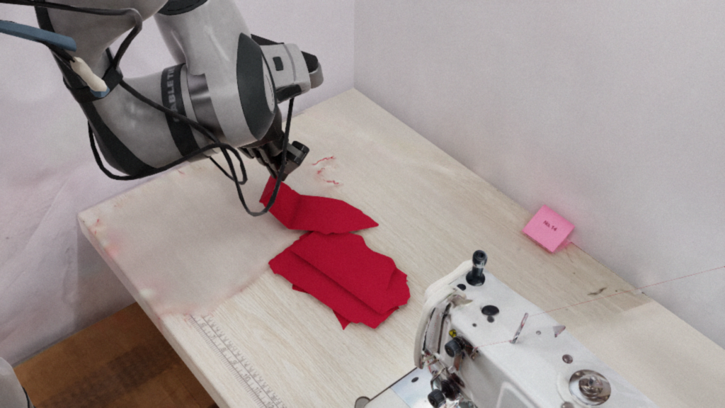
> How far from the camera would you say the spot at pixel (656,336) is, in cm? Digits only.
101.3
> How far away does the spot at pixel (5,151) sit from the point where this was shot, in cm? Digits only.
103.7
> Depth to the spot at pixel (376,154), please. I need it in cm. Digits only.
128.3
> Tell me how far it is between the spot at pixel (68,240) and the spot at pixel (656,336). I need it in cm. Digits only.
86.9
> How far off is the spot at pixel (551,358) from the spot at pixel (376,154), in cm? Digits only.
63.0
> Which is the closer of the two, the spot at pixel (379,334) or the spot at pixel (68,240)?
spot at pixel (379,334)
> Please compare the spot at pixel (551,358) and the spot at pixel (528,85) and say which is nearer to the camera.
spot at pixel (551,358)
